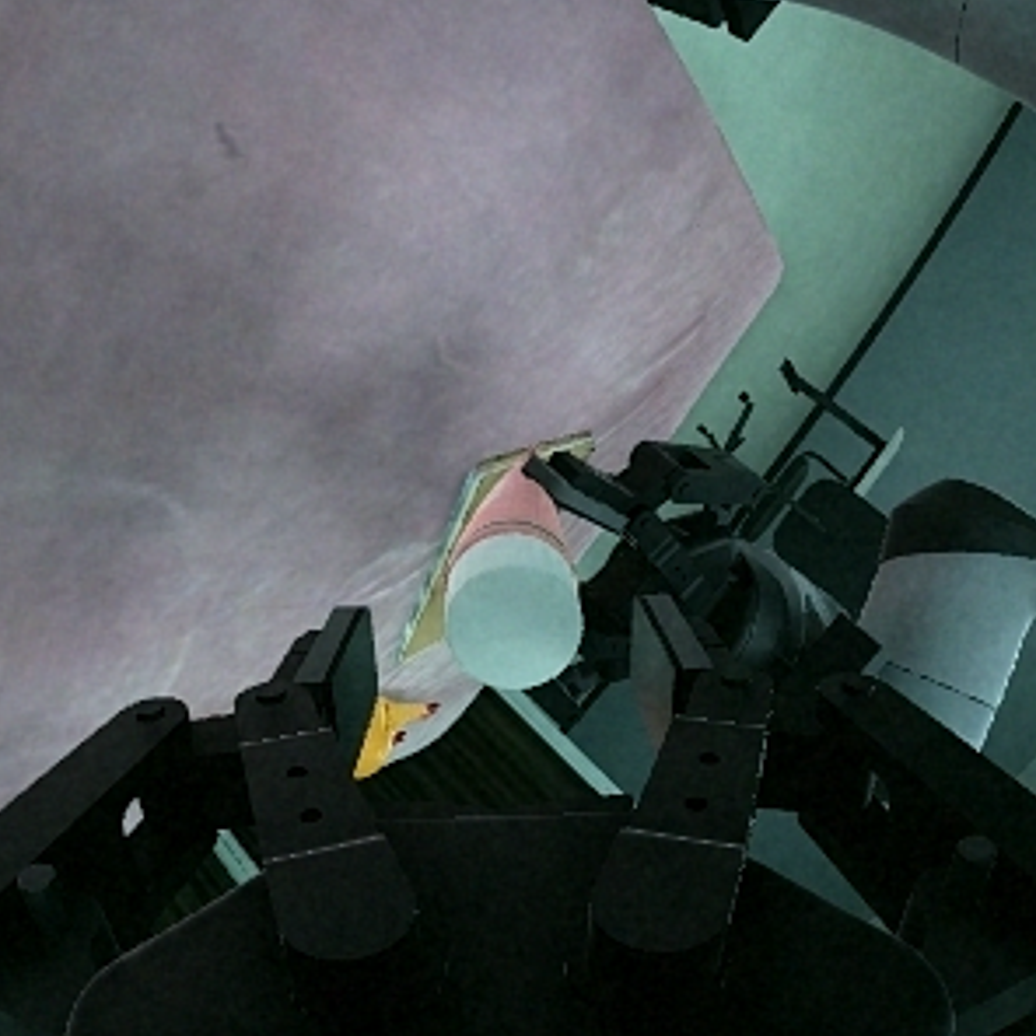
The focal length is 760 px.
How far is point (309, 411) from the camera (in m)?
0.368
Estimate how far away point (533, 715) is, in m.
1.097
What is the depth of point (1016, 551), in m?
0.319
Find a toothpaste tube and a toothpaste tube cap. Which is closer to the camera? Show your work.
Toothpaste tube: at (512, 505), depth ≈ 20.9 cm
Toothpaste tube cap: at (502, 635), depth ≈ 17.1 cm
Depths: 17.1 < 20.9
Closer to the camera: toothpaste tube cap
